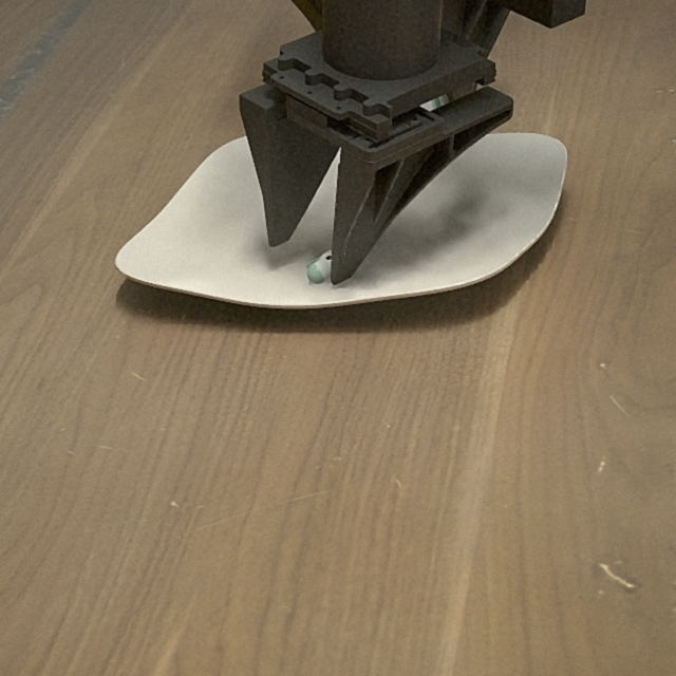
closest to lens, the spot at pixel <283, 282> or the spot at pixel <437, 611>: spot at pixel <437, 611>
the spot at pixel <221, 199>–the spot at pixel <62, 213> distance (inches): 4.1
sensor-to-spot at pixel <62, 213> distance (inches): 47.0
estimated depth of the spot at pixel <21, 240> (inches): 45.9
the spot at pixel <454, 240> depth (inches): 42.2
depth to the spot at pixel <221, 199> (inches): 45.2
